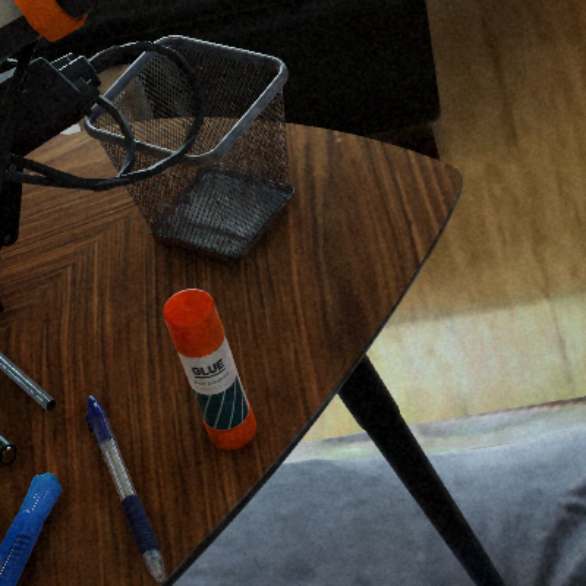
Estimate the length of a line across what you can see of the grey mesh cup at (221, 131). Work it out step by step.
True span ≈ 13.1 cm
Edge pixels: (196, 251), (240, 48)
Apparent span = sqrt((240 - 196)^2 + (251 - 48)^2) = 208 px
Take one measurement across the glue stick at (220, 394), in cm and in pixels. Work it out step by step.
True span ≈ 2.6 cm
Edge pixels: (197, 403), (242, 387)
Apparent span = sqrt((242 - 197)^2 + (403 - 387)^2) = 48 px
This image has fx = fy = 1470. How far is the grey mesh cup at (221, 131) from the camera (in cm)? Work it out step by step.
Depth = focal length * true span / apparent span = 1470 * 13.1 / 208 = 92.6 cm
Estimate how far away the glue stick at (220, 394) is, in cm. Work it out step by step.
Depth = focal length * true span / apparent span = 1470 * 2.6 / 48 = 79.6 cm
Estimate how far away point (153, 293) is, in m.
0.921
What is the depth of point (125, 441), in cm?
84.3
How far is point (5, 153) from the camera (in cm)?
65.1
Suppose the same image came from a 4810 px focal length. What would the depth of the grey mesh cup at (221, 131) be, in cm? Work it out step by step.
Depth = focal length * true span / apparent span = 4810 * 13.1 / 208 = 302.9 cm
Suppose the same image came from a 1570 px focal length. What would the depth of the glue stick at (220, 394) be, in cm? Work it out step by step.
Depth = focal length * true span / apparent span = 1570 * 2.6 / 48 = 85.0 cm
